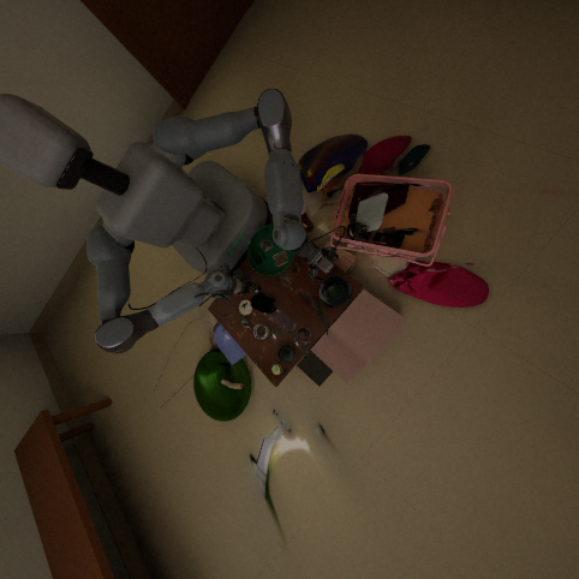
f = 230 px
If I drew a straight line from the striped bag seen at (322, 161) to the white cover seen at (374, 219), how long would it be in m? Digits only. 0.49
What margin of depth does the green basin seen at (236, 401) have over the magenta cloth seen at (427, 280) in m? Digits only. 0.34
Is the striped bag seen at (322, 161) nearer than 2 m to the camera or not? yes
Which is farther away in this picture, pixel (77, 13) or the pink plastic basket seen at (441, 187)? pixel (77, 13)
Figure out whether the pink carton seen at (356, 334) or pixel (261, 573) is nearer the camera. pink carton seen at (356, 334)
